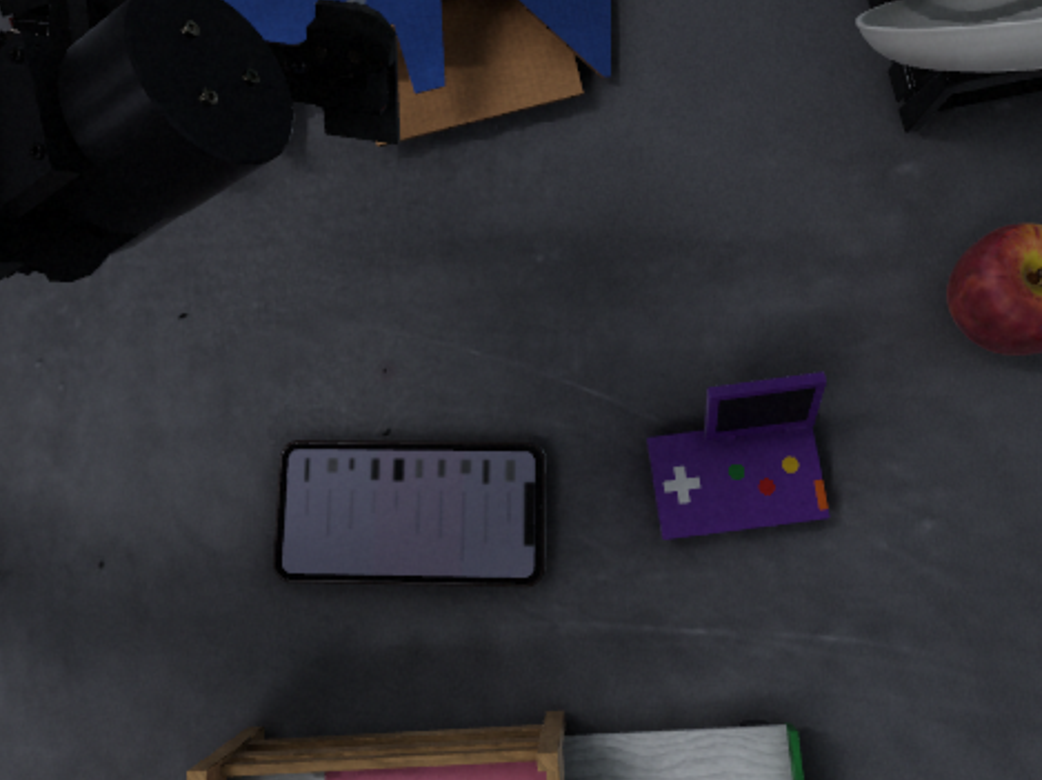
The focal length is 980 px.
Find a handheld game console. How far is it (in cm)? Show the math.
Location: (774, 427)
Edges: (651, 467), (814, 446)
Span in the image = sqrt((814 - 651)^2 + (467 - 446)^2) = 164 px
Actual span ≈ 9.1 cm
Depth = focal length * actual span / span in the image = 980 * 9.1 / 164 = 54.4 cm
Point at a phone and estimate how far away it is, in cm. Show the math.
Location: (436, 541)
Edges: (275, 513), (545, 513)
Span in the image = 545 - 275 = 270 px
Actual span ≈ 15.6 cm
Depth = focal length * actual span / span in the image = 980 * 15.6 / 270 = 56.6 cm
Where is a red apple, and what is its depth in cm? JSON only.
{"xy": [1027, 294], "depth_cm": 50.4}
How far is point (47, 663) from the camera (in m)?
0.562
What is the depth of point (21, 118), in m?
0.283
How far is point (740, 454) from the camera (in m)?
0.544
